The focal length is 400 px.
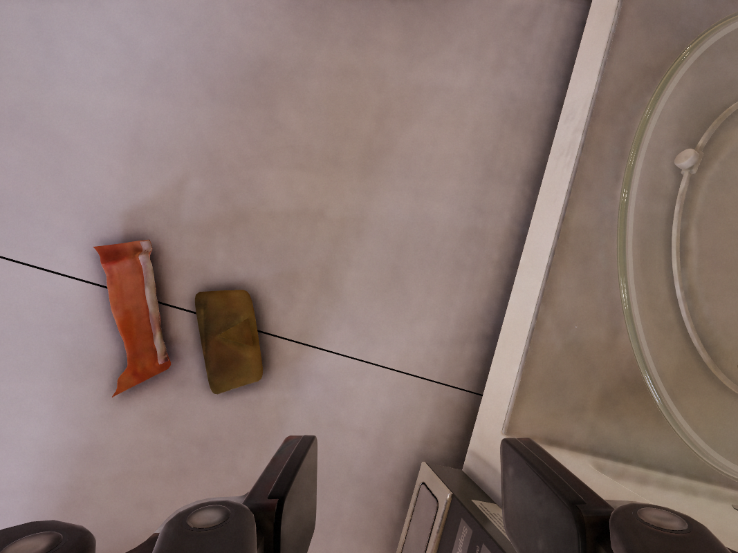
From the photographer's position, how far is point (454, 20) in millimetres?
309

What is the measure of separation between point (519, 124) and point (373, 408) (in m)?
0.26

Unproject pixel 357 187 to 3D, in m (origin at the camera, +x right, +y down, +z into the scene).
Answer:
(-0.008, -0.064, 0.291)

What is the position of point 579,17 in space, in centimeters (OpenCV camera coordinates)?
(18.1, -22.3, 34.1)

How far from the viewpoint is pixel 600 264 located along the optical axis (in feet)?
0.92

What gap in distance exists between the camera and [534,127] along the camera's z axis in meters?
0.33

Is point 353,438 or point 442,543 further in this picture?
point 353,438

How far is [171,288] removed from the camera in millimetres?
259

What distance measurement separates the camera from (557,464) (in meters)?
0.08

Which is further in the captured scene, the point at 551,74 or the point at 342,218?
the point at 551,74

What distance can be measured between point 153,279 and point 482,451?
0.787 ft

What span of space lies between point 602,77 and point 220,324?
0.31 m

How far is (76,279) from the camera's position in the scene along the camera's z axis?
245 millimetres

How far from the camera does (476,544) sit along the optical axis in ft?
0.67

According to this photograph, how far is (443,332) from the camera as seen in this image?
0.31 metres

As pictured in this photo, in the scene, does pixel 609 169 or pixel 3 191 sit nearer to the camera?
pixel 3 191

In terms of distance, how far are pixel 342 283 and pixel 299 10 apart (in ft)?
0.63

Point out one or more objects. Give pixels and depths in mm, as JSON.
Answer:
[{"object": "orange sachet", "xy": [128, 291], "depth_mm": 243}, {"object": "olive-brown block", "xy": [237, 326], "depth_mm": 259}]
